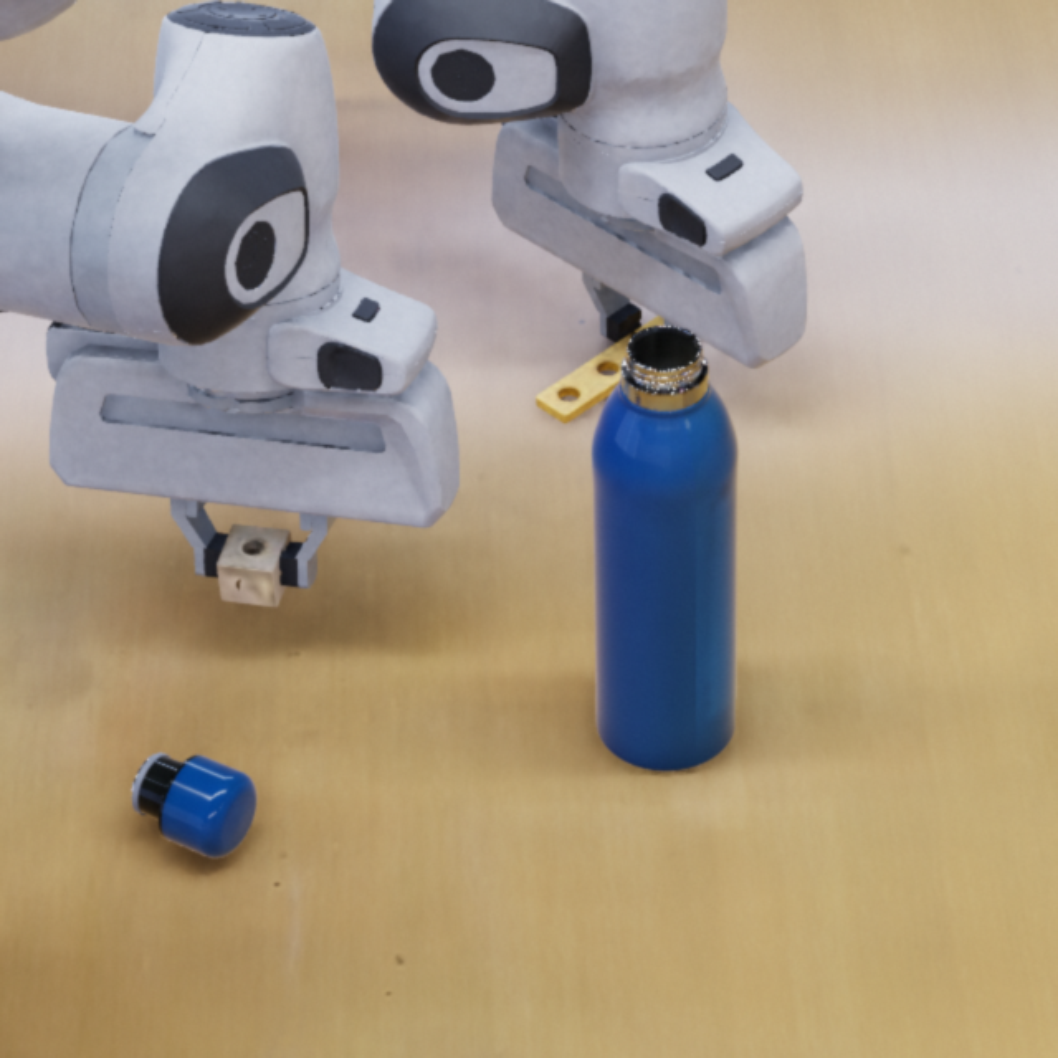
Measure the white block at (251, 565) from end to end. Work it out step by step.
Physical size: about 3.9 cm
Edge pixels: (248, 603), (256, 525)
Size in the image = sqrt((256 - 248)^2 + (603 - 525)^2) = 78 px
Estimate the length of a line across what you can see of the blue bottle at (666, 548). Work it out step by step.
Physical size: about 6.7 cm
Edge pixels: (593, 548), (736, 548)
Size in the image = 736 - 593 = 143 px
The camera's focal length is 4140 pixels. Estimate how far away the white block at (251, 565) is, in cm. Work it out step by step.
Distance from the camera = focal length * physical size / size in the image = 4140 * 3.9 / 78 = 207.0 cm
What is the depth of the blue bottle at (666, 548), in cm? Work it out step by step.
Distance from the camera = focal length * physical size / size in the image = 4140 * 6.7 / 143 = 194.0 cm
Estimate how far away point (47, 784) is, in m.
2.005
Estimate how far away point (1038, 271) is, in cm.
229.2
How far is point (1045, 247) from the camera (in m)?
2.309
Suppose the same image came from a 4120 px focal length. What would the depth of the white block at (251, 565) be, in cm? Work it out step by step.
Distance from the camera = focal length * physical size / size in the image = 4120 * 3.9 / 78 = 206.0 cm
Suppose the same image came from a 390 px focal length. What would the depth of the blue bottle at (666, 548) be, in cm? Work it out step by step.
Distance from the camera = focal length * physical size / size in the image = 390 * 6.7 / 143 = 18.3 cm
